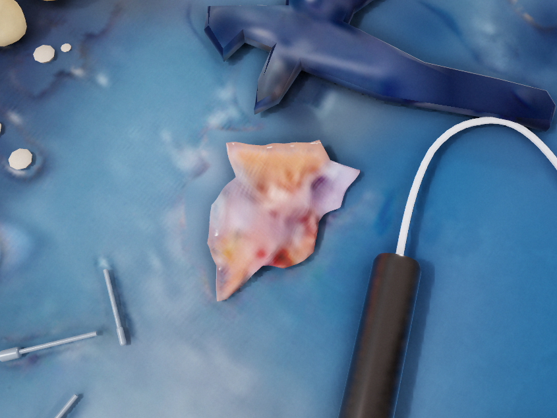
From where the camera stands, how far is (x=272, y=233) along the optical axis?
272 millimetres

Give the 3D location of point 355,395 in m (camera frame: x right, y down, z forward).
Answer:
(0.033, 0.080, 0.238)

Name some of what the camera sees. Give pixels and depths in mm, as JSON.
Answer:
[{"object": "jagged orange pink scrap", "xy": [272, 182], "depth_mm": 282}]

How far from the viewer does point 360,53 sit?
12.15 inches

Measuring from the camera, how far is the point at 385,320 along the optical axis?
0.247 m

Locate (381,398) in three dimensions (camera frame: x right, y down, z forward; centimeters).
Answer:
(4.4, 8.0, 23.6)

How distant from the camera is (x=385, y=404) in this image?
0.773 feet

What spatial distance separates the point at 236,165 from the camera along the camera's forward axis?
0.284 m

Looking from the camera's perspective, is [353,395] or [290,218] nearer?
[353,395]

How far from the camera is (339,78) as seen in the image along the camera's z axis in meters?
0.306

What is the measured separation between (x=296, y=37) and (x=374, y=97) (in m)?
0.056

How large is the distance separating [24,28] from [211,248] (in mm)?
174

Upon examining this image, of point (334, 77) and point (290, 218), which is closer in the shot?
point (290, 218)

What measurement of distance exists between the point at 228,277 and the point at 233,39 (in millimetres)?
136

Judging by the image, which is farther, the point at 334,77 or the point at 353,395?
the point at 334,77

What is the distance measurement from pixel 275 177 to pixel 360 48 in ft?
0.300

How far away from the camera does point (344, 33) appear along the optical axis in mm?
313

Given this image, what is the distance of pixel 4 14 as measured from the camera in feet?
1.011
